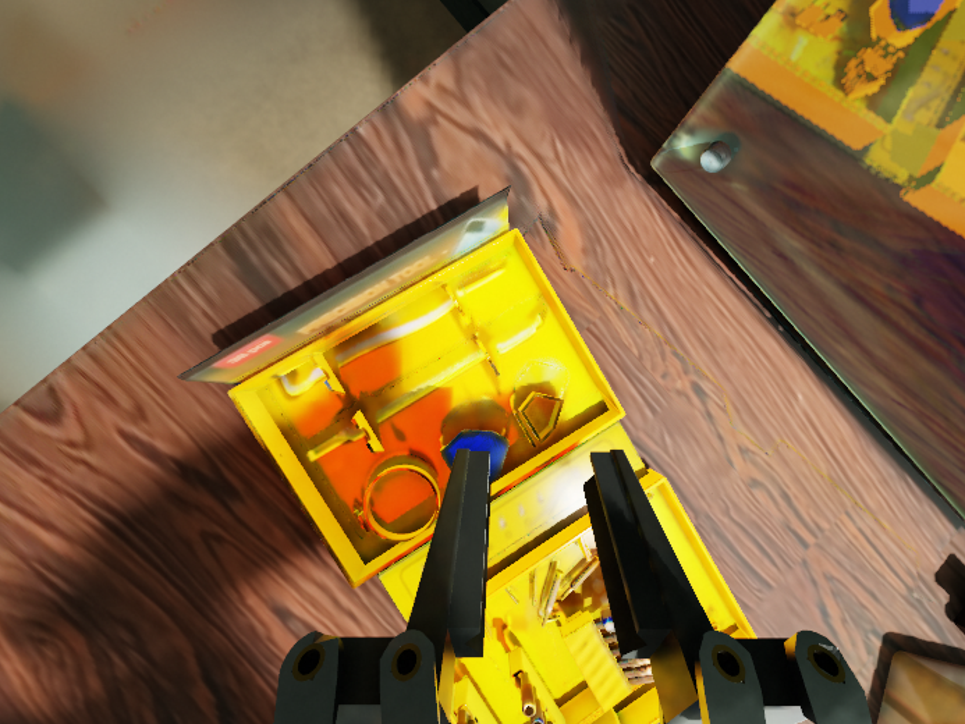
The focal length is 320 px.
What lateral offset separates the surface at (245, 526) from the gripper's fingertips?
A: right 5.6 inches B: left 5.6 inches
B: left 5.6 inches
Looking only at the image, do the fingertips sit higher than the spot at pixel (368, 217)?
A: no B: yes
A: no
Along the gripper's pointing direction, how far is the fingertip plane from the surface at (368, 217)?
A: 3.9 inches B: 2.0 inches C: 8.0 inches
A: 3.9 inches
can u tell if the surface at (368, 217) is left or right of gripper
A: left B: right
A: left
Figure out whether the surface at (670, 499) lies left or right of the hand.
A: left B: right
B: right
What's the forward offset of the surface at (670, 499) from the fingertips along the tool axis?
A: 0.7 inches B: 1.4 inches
A: 0.7 inches
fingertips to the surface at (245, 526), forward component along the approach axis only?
0.3 inches
